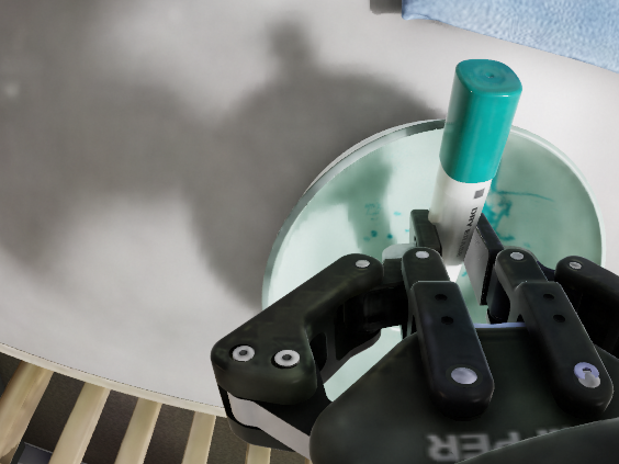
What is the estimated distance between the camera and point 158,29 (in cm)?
18.8

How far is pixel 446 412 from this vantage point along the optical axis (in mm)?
72

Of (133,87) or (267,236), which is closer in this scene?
(133,87)

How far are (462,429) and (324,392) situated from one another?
0.031 m

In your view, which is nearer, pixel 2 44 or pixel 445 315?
pixel 445 315

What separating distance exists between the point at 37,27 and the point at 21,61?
2.1cm

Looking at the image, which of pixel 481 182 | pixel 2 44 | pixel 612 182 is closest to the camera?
pixel 481 182

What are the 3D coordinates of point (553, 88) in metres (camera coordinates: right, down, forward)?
(0.130, -0.078, 0.197)

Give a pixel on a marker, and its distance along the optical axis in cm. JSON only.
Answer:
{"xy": [456, 203], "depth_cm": 13.4}

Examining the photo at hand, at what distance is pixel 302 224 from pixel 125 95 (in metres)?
0.114

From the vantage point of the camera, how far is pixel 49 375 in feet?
1.277

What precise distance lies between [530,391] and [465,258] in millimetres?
93

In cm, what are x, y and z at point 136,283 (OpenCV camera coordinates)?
(-10.6, 3.1, 24.8)

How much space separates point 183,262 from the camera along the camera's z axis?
0.794 feet

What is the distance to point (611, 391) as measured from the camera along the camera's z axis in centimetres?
6.5

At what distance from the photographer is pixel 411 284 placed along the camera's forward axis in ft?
0.365

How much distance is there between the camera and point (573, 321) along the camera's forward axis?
0.275ft

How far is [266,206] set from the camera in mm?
228
